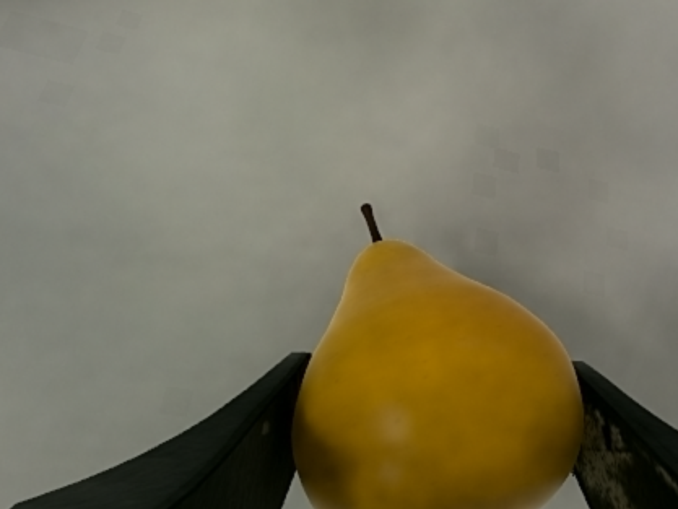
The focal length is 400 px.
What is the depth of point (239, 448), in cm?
7.3
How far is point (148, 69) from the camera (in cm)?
20.6
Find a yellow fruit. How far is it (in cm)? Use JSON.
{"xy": [431, 361], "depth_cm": 7.9}
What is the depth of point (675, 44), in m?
0.295
